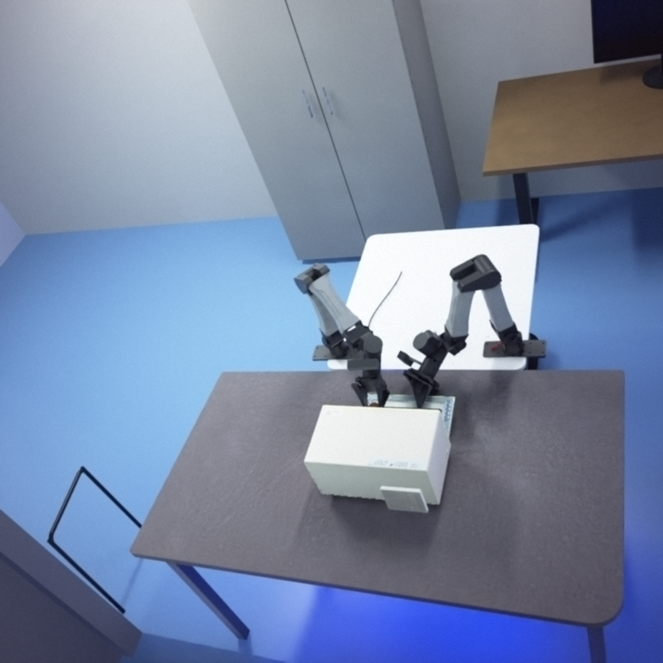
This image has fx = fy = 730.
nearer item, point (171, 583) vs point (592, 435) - Point (592, 435).
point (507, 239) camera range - 2.77 m.
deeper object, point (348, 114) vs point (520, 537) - Point (348, 114).
